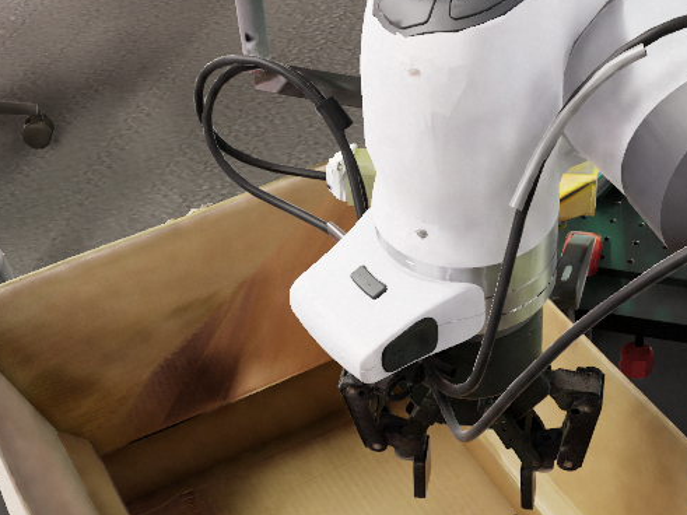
[INFO] the point at column 503, row 193 observed depth: 61.2cm
[INFO] real distance the point at column 129, row 297 to the point at column 49, row 414: 10.7cm
[INFO] the point at column 308, row 365 distance from lens: 112.1cm
[INFO] the point at column 49, row 414 camera distance: 103.3cm
